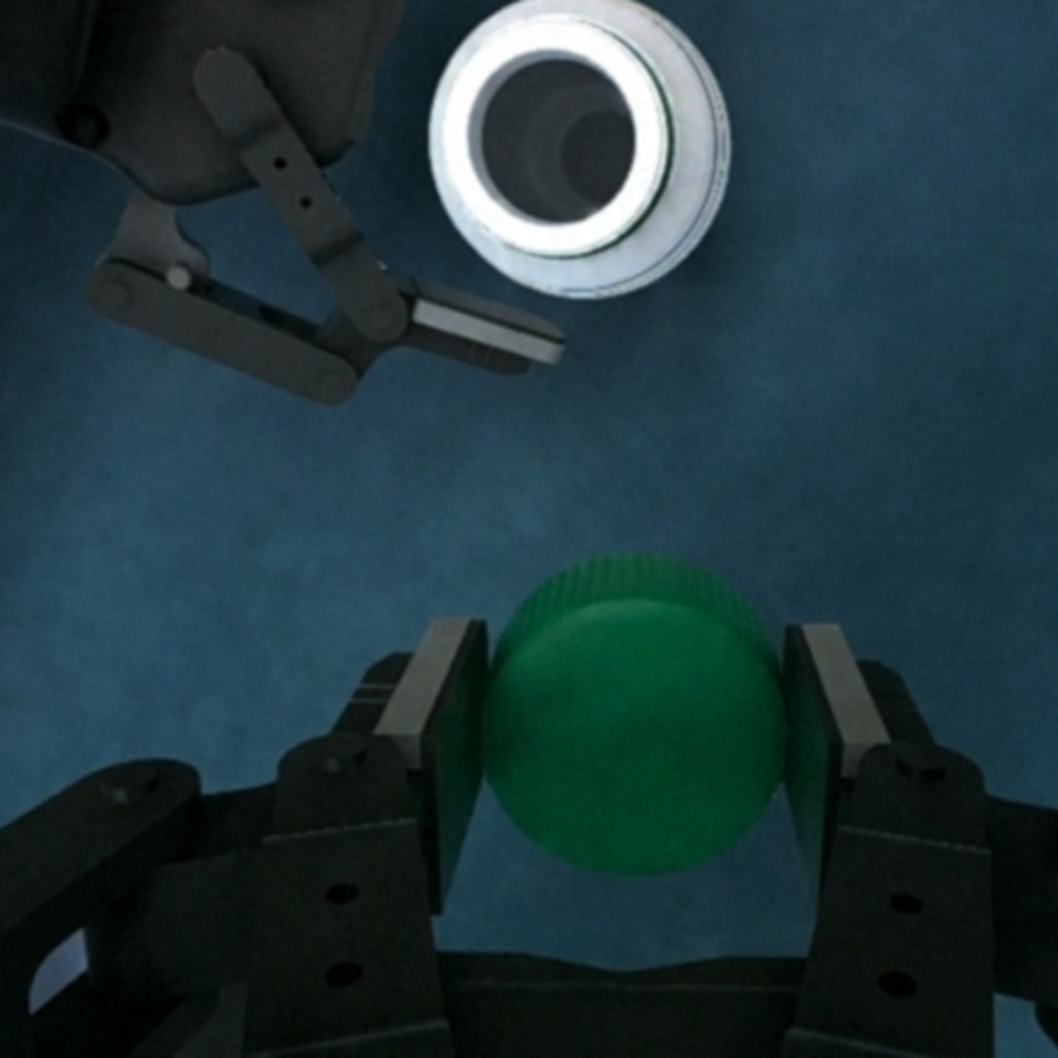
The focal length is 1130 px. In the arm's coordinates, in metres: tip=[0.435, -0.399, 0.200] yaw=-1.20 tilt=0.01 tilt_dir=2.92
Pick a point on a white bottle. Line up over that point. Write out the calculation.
White bottle: pixel (568, 177)
Spot straight below the gripper: (649, 388)
Error right in the picture: about -0.026 m
Error up in the picture: about 0.067 m
Picture right, in the arm's axes = (cos(yaw), sin(yaw)) = (cos(-1.20), sin(-1.20)) = (0.362, -0.932)
Picture up, in the arm's axes = (-sin(yaw), cos(yaw)) = (0.932, 0.362)
Move = error right * picture right + error up * picture up = -0.026 * (0.362, -0.932) + 0.067 * (0.932, 0.362) = (0.053, 0.048) m
Goal = tip + move = (0.435, -0.399) + (0.053, 0.048) = (0.488, -0.351) m
Length of the move = sqrt(0.053^2 + 0.048^2) = 0.072 m
Lined up before moving (within 0.02 m)? 0.072 >= 0.02, so no
